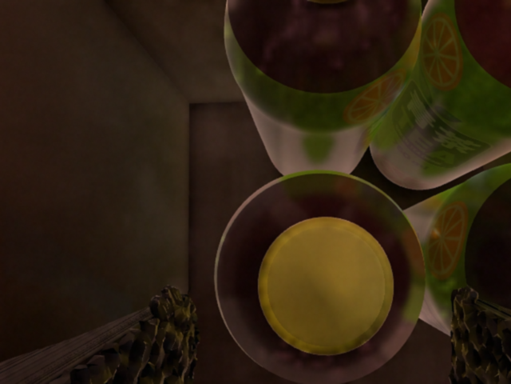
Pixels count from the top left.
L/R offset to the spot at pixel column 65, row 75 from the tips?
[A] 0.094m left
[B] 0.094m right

[A]

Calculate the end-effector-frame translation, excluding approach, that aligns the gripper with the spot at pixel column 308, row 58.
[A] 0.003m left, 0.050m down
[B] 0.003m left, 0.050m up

[B]

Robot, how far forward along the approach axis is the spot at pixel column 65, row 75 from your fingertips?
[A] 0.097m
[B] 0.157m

[A]

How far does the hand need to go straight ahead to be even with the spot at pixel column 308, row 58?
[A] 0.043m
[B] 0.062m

[B]

